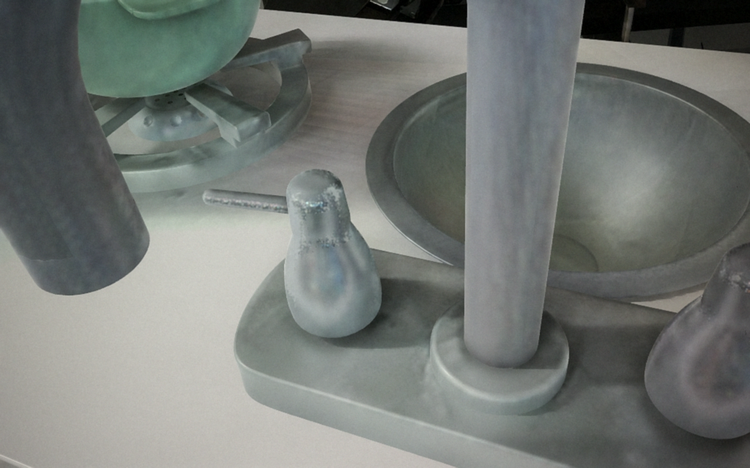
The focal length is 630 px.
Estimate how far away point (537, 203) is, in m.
0.12
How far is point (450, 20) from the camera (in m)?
0.71
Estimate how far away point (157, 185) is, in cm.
26.5
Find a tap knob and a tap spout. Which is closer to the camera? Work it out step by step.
Tap knob: at (338, 287), depth ≈ 16.5 cm
Tap spout: at (505, 172), depth ≈ 12.0 cm
Comparison: 12.0 < 16.5
Closer to the camera: tap spout
